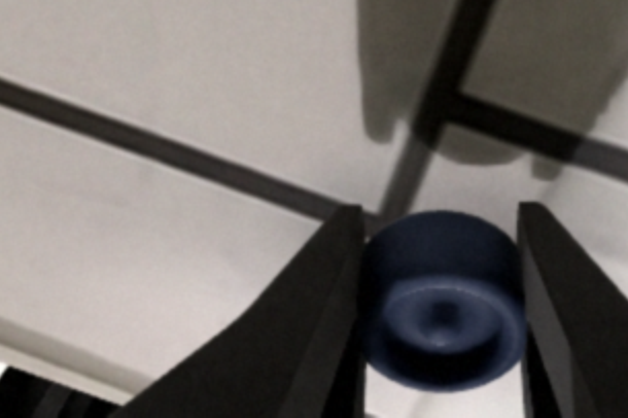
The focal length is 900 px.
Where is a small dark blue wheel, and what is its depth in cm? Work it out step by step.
Location: (431, 309)
Opposite edges: (441, 210), (441, 392)
Span in the image = 392 − 210 = 182 px
Physical span ≈ 2.3 cm
Distance = focal length × physical span / span in the image = 900 × 2.3 / 182 = 11.4 cm
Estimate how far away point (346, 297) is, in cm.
9.6
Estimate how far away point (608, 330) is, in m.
0.076
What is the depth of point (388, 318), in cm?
10.7
